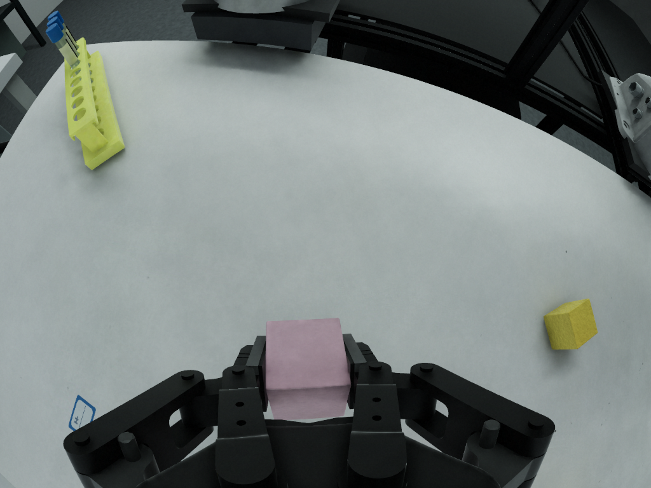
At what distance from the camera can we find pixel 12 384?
0.606 ft

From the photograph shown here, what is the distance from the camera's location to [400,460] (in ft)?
0.17

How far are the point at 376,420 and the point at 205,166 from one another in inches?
9.97

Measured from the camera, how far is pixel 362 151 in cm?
27.4

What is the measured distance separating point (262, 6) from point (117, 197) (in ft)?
0.77

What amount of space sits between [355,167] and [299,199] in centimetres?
5.7

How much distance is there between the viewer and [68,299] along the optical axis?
0.22 meters

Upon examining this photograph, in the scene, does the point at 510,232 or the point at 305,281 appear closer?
the point at 305,281

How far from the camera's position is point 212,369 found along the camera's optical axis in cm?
21.4

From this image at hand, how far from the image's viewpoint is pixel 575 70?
394 mm

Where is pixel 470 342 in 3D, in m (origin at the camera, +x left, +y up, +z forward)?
(-0.119, -0.081, 0.231)

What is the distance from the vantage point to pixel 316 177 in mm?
263

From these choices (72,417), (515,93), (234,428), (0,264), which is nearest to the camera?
(234,428)

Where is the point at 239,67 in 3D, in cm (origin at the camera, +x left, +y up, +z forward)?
(9.4, 19.3, 29.8)

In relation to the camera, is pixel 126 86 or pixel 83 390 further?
pixel 126 86

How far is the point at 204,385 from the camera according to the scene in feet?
0.32

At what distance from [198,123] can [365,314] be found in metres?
0.23
